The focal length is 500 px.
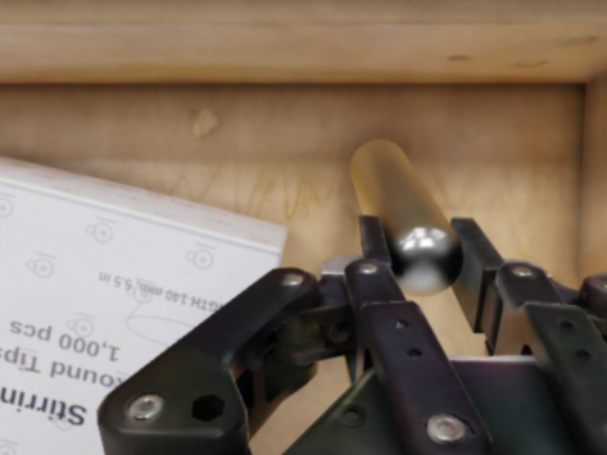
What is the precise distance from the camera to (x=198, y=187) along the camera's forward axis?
250 millimetres

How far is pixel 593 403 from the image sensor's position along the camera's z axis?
2.95 inches

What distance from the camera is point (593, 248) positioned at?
0.760ft

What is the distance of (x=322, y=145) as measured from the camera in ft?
0.806

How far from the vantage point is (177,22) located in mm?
155

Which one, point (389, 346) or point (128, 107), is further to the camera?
point (128, 107)

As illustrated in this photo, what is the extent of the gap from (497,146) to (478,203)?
0.029m

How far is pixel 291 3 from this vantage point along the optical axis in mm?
153

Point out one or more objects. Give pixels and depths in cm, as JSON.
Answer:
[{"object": "metallic cylinder", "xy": [429, 235], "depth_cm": 14.5}]

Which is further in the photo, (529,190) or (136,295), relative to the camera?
(529,190)

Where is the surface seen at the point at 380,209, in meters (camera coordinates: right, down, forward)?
(0.026, -0.006, 0.167)

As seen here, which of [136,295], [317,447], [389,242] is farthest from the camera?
[136,295]

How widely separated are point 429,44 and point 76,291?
0.514ft

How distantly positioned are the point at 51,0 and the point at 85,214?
7.2 centimetres

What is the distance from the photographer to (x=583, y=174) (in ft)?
0.790

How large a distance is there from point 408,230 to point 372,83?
11.8cm

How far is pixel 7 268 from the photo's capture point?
190mm

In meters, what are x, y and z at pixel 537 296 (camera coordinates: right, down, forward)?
(0.053, 0.016, 0.112)
